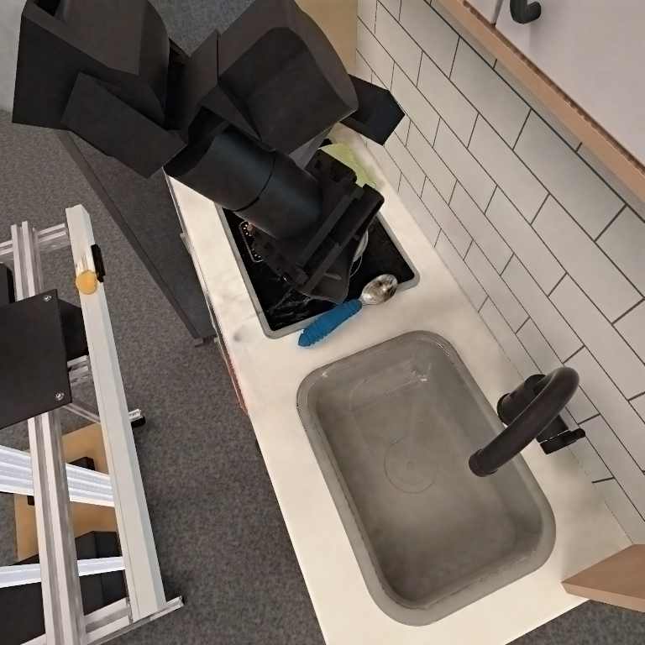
3D distance between the surface at (547, 29) and the spoon located at (374, 292): 30.6 centimeters.
measured distance the surface at (111, 127) to the surface at (97, 553): 88.0 centimeters.
the surface at (8, 367)–the surface at (606, 623) distance: 117.9 centimeters.
direct distance the surface at (563, 453)–the surface at (147, 201): 76.7 centimeters.
measured depth of the spoon located at (374, 292): 47.8 centimeters.
